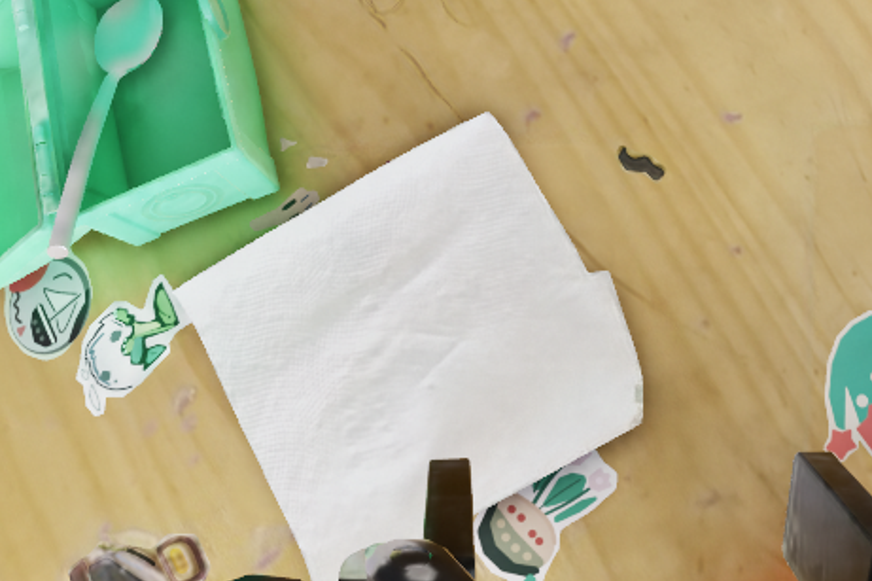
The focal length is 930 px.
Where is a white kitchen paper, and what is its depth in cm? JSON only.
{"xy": [375, 334], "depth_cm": 36.8}
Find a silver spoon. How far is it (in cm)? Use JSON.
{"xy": [116, 33], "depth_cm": 39.2}
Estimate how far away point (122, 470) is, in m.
0.383
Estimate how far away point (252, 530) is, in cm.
37.2
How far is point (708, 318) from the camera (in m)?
0.351
